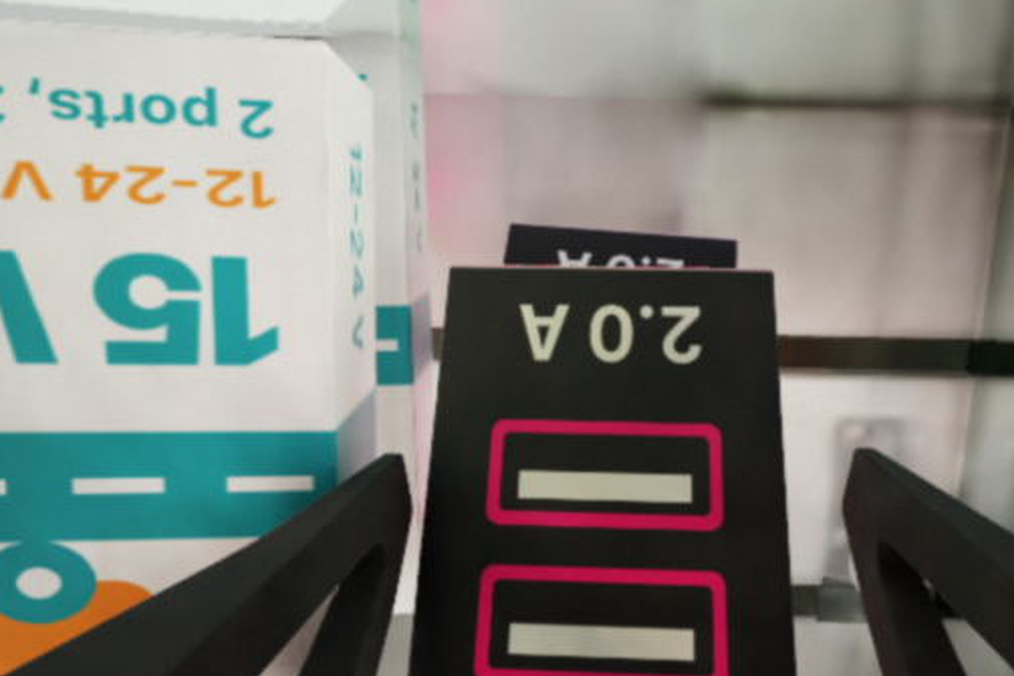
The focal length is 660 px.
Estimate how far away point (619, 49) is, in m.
0.152
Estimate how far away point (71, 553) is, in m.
0.096
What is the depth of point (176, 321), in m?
0.094
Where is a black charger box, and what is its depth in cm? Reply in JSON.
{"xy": [549, 614], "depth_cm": 10.8}
